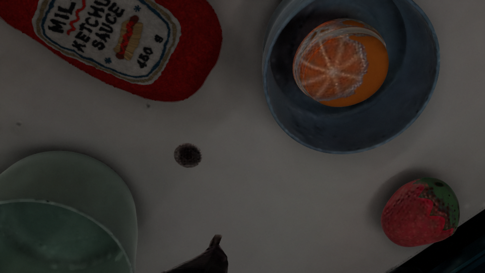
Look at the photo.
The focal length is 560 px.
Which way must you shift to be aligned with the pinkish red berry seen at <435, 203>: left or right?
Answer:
Right.
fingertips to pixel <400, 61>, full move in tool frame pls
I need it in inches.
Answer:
2.7 in right, 3.1 in up, 8.8 in forward.
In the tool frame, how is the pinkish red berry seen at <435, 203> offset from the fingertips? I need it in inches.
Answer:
3.9 in right, 1.0 in down, 9.1 in forward.
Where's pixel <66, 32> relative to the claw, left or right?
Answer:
Left.
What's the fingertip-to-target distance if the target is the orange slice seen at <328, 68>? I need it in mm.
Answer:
188 mm.
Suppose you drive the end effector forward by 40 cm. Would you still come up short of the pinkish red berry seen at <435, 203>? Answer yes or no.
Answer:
No.
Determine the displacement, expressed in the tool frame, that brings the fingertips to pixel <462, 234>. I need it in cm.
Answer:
16.8 cm right, 8.4 cm down, 37.0 cm forward.
